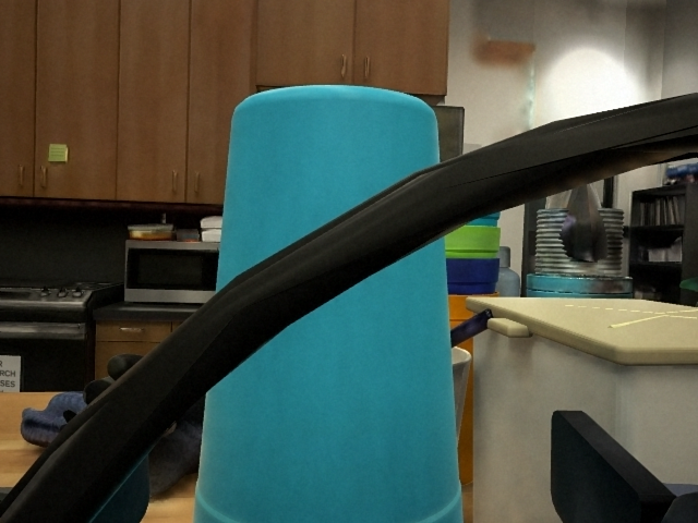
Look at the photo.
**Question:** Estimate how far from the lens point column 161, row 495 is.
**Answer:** 42.2 centimeters

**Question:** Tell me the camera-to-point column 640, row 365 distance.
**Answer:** 18.8 centimeters

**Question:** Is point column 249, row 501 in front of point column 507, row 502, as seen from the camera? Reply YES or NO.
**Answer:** YES

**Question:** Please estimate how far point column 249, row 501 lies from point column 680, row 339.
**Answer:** 15.8 centimeters

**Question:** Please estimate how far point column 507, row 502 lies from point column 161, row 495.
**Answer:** 25.8 centimeters

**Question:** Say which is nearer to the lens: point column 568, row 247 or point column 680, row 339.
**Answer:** point column 680, row 339

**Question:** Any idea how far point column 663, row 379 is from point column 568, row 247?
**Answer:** 35.9 centimeters

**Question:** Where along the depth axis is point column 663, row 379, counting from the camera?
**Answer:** 19.2 centimeters

